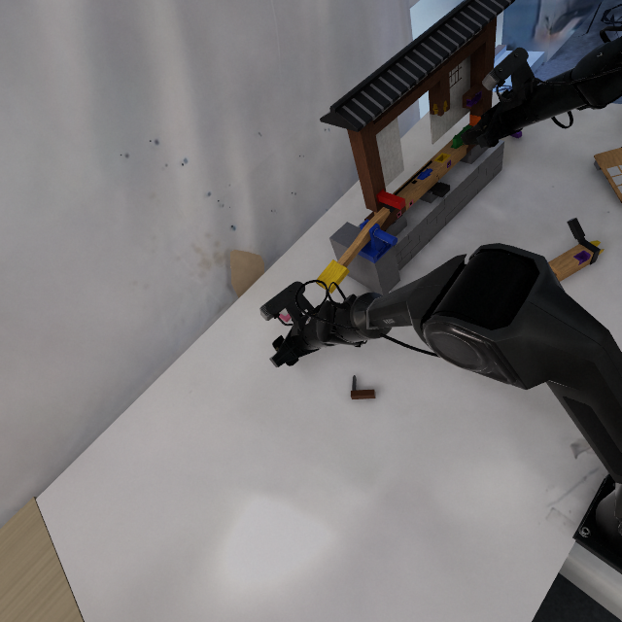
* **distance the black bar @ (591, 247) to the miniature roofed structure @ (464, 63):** 412 mm
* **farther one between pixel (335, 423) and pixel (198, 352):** pixel (198, 352)
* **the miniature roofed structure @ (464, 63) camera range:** 732 mm
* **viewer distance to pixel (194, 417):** 774 mm
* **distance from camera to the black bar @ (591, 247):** 688 mm
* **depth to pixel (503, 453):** 574 mm
